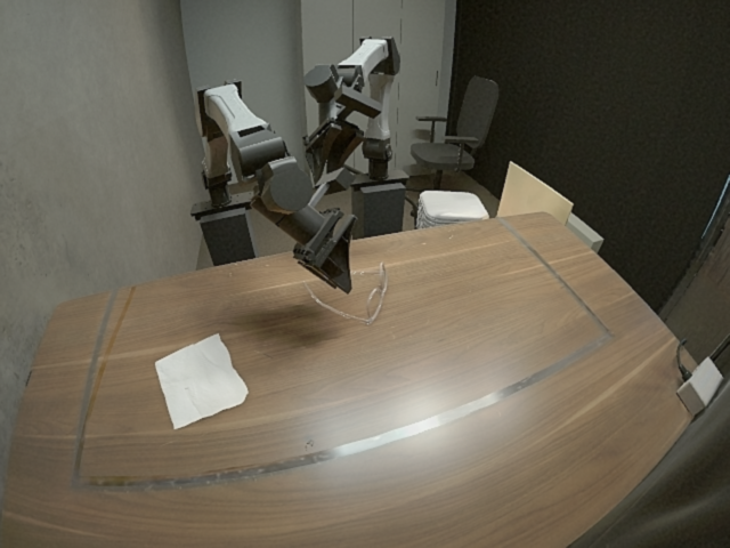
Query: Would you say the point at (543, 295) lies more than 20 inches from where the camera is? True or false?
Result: True
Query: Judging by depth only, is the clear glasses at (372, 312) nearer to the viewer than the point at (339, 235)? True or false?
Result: False
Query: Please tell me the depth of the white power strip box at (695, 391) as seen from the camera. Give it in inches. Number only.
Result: 13.9
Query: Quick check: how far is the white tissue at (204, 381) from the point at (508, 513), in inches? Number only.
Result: 19.7
